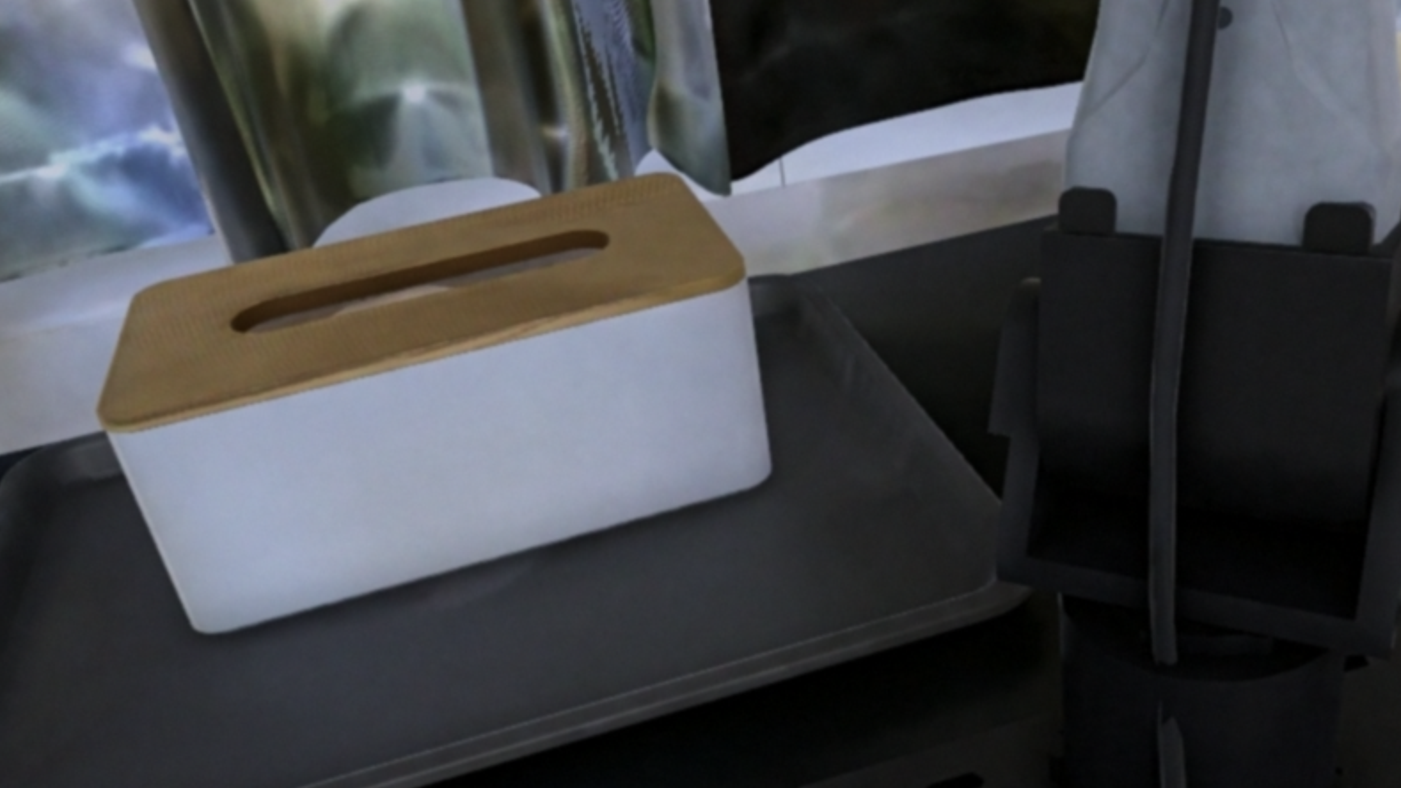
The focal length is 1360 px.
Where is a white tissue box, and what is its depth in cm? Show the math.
Pixel: (324, 467)
Edges: (152, 535), (761, 386)
Apparent span = √((761 − 152)² + (535 − 386)²) = 627 px
Real span ≈ 21.4 cm
Distance from the camera = focal length × real span ÷ apparent span = 1360 × 21.4 ÷ 627 = 46.4 cm
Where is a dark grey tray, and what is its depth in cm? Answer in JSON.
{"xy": [70, 583], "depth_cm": 52.6}
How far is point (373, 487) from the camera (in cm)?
47.1
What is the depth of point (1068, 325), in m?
0.28
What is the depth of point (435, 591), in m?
0.49
